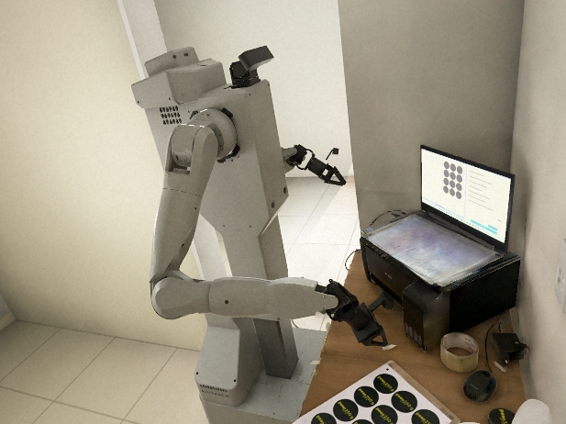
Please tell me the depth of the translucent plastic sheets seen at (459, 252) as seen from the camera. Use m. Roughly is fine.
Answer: 1.12 meters
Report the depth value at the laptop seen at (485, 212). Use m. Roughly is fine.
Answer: 1.10 meters
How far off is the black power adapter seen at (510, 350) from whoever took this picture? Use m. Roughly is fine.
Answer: 1.00 meters
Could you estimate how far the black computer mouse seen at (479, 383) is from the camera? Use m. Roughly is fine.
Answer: 0.93 meters
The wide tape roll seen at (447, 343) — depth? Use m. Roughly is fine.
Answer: 1.07 meters
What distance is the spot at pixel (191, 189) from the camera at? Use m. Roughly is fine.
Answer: 1.08 meters
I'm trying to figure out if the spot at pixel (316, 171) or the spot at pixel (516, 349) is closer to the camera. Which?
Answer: the spot at pixel (516, 349)
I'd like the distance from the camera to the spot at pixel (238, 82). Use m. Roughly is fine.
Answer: 1.20 meters
